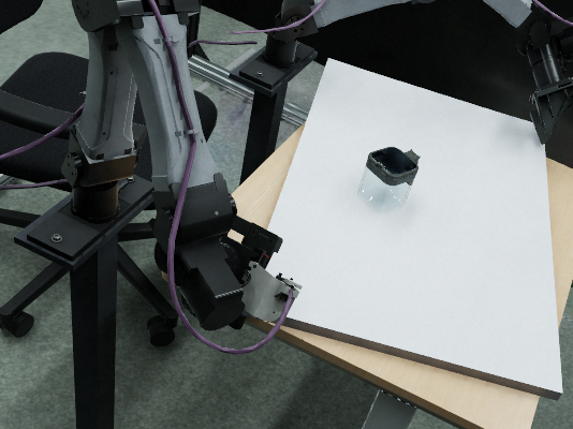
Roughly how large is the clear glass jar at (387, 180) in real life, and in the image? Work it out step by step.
Physical size ≈ 12.1 cm
Edges: (378, 213), (397, 148)
Apparent size = √((397 − 378)² + (213 − 148)²) = 68 px
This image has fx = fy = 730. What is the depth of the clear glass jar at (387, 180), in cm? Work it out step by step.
Depth = focal length × physical size ÷ apparent size = 730 × 12.1 ÷ 68 = 129.9 cm
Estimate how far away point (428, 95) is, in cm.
164.9
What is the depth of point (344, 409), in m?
1.831
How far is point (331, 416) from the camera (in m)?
1.804
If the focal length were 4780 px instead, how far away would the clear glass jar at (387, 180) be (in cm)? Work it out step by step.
Depth = focal length × physical size ÷ apparent size = 4780 × 12.1 ÷ 68 = 850.6 cm
